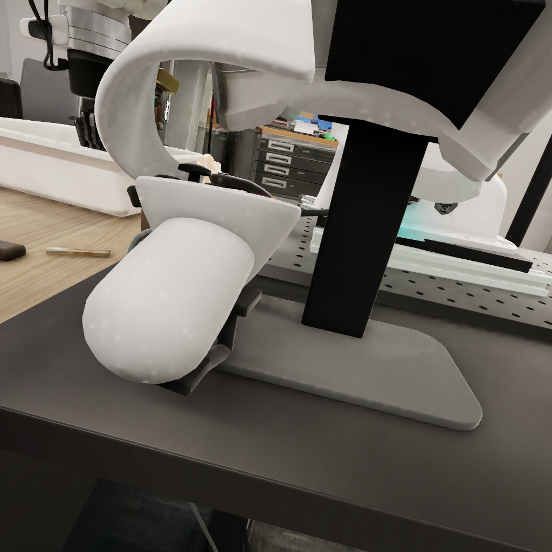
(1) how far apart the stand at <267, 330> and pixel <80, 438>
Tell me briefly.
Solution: approx 9.6 cm
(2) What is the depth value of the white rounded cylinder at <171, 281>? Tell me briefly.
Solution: About 8.2 cm.
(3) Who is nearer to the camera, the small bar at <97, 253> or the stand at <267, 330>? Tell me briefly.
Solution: The stand is closer.
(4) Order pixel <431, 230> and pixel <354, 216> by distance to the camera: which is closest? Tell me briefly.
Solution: It's pixel <354, 216>.
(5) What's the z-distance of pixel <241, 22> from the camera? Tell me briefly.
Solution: The camera is 8.5 cm from pixel <241, 22>.
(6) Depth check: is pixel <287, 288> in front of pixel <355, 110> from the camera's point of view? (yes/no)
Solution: no
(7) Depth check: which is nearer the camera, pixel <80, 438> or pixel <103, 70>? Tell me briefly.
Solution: Pixel <80, 438> is closest.
